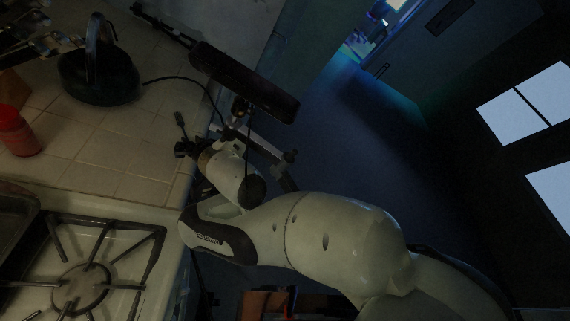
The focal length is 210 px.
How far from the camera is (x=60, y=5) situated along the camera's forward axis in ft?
2.21

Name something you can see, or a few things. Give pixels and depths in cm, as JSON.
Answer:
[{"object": "dark green kettle", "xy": [100, 85], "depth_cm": 52.6}, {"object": "red shaker", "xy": [22, 140], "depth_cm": 40.9}, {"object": "burner grate", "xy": [10, 280], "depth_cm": 36.3}, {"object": "long black rack", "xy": [137, 7], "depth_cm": 78.7}]

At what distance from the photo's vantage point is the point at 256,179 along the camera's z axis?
398 millimetres

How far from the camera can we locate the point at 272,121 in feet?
7.53

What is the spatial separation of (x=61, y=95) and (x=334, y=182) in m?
2.16

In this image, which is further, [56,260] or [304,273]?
[56,260]

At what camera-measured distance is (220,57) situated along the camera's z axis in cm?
28.6

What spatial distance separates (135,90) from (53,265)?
1.510 ft

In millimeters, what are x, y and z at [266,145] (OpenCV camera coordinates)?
(-35, -29, 392)

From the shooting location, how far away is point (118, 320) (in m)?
0.41

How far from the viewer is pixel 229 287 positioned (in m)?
1.32

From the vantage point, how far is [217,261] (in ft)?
4.44

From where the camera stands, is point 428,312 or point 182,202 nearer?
point 428,312

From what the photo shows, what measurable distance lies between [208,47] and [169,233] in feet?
1.47

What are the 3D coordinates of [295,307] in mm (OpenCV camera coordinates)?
(32, 468, 651)

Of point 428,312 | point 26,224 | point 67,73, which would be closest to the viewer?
point 428,312

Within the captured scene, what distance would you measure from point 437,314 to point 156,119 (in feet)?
2.47

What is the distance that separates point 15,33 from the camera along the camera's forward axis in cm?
32.5
